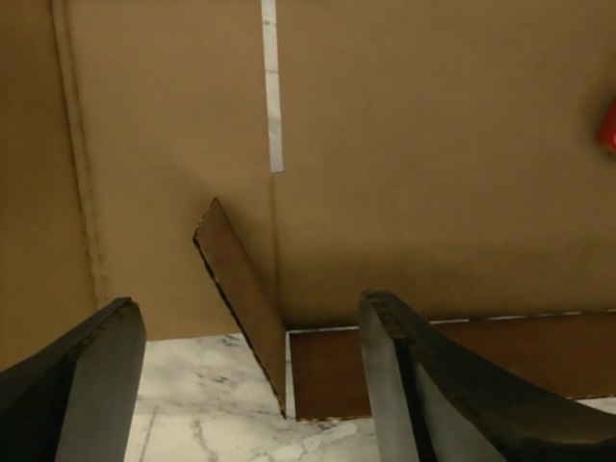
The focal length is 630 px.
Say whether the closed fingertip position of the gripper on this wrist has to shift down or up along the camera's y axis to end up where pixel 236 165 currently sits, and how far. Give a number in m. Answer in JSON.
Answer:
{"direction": "up", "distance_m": 0.035}

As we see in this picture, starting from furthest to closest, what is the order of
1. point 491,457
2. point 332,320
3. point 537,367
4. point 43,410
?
point 332,320
point 537,367
point 43,410
point 491,457

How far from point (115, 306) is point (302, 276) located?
0.102m

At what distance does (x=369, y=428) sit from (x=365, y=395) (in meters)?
0.070

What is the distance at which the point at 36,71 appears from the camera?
19.5 cm

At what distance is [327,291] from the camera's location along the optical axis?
0.232 m

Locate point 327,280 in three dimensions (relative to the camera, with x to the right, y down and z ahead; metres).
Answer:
(0.007, 0.018, 0.231)

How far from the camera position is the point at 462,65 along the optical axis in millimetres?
212

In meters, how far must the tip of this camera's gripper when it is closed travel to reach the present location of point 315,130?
0.086

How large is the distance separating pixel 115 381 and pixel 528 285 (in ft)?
0.540

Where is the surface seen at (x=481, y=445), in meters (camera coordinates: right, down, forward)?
(0.021, 0.025, 0.075)

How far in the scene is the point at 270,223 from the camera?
0.224 metres

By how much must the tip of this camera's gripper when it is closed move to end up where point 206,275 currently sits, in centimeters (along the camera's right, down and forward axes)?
(-2.3, 0.4, 8.3)

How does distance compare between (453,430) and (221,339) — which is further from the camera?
(221,339)

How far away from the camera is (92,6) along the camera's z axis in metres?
0.198

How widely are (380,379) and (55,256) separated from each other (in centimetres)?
12.9

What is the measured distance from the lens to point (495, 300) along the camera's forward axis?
0.780 ft

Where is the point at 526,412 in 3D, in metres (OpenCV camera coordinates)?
(0.027, 0.023, 0.079)

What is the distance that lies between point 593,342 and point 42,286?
186mm

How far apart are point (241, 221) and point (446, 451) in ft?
0.469

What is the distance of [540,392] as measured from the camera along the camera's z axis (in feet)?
0.287

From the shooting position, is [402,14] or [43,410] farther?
[402,14]

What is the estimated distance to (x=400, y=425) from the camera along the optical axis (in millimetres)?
110

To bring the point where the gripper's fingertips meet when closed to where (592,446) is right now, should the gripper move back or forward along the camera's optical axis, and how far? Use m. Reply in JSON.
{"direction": "back", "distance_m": 0.092}

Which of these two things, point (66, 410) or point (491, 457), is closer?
point (491, 457)

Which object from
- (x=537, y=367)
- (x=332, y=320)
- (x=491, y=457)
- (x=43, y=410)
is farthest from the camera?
(x=332, y=320)

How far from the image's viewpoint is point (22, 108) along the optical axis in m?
0.193
